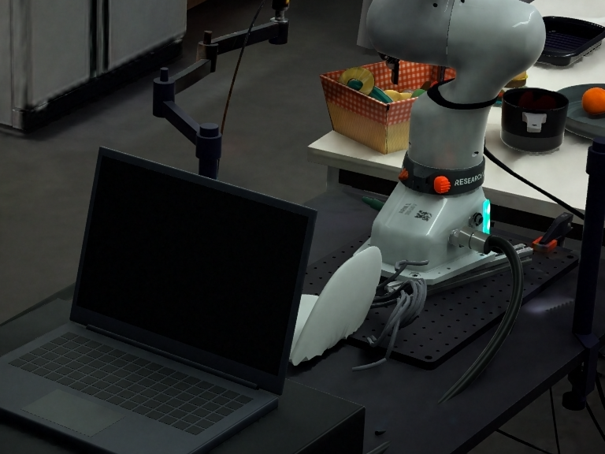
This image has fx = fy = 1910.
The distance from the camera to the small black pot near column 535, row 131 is 10.2 ft.
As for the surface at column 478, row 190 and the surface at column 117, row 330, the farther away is the surface at column 478, row 190.
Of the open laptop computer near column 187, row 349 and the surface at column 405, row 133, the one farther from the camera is the surface at column 405, row 133.
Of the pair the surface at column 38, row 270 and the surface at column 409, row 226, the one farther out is the surface at column 38, row 270.
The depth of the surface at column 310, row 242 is 7.3 ft.
